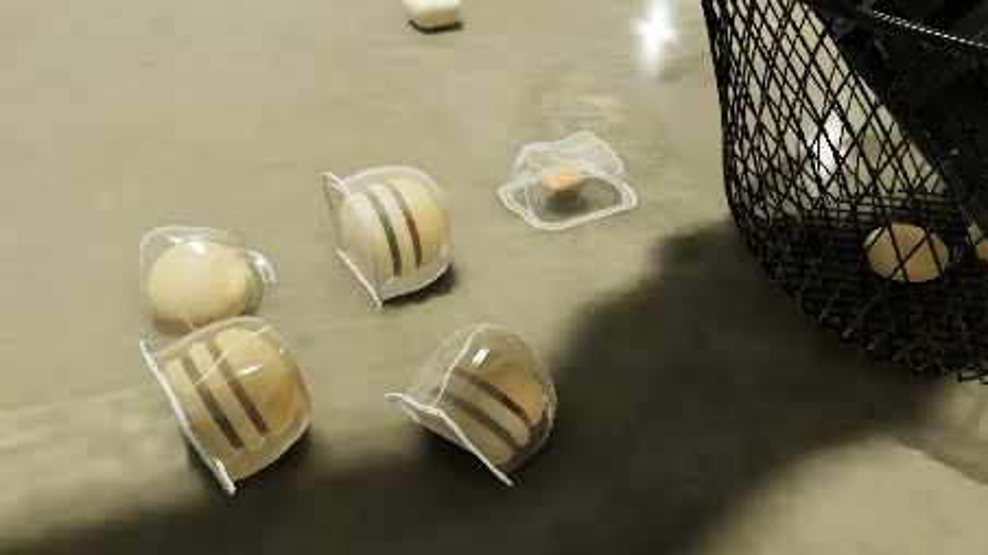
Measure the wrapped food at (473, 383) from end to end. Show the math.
True size ≈ 3.5 cm
Edge pixels: (432, 353), (546, 436)
Size in pixels = √((546 − 432)² + (436 − 353)²) = 141 px
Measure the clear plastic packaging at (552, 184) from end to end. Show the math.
True size ≈ 4.1 cm
Edge pixels: (502, 200), (621, 164)
Size in pixels = √((621 − 502)² + (200 − 164)²) = 124 px
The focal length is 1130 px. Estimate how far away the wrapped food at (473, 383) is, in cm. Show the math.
Distance from the camera = focal length × true size / size in pixels = 1130 × 3.5 / 141 = 28.0 cm
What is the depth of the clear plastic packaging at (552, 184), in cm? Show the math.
Distance from the camera = focal length × true size / size in pixels = 1130 × 4.1 / 124 = 37.4 cm
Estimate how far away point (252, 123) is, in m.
0.414
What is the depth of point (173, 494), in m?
0.267
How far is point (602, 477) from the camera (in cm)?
27.6
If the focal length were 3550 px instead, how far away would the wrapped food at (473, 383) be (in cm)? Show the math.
Distance from the camera = focal length × true size / size in pixels = 3550 × 3.5 / 141 = 88.1 cm
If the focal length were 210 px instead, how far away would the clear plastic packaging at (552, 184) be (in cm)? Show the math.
Distance from the camera = focal length × true size / size in pixels = 210 × 4.1 / 124 = 6.9 cm
